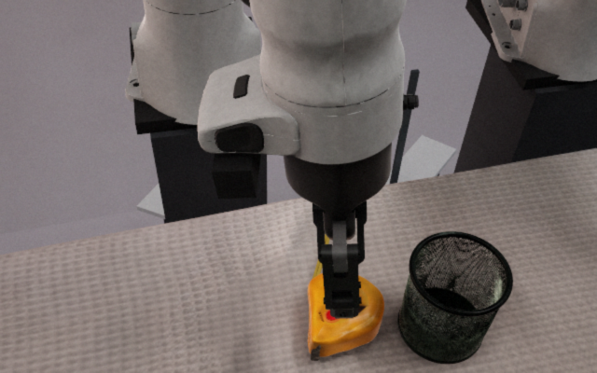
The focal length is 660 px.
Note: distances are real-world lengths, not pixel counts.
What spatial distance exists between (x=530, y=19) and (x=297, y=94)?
1.916 ft

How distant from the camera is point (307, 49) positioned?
348 millimetres

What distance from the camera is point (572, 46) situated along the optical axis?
83.8cm

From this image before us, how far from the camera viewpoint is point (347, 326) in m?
0.57

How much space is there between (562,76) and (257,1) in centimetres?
63.6

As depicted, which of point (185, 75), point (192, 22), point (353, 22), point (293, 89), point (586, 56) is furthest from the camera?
point (586, 56)

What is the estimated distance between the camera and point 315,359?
0.58 metres

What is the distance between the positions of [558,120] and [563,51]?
0.350 feet

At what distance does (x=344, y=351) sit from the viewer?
586 millimetres

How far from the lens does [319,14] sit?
329mm

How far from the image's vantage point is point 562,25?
0.83 m

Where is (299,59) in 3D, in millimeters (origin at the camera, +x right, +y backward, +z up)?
(1, -357, 69)

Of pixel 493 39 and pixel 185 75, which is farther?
pixel 493 39

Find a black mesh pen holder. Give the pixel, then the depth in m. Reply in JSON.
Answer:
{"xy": [444, 338], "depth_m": 0.556}

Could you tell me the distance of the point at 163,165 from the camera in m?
0.82

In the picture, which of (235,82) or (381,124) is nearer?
(381,124)

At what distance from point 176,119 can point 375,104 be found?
447mm

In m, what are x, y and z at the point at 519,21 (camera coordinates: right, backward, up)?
(0.298, -0.887, 0.222)
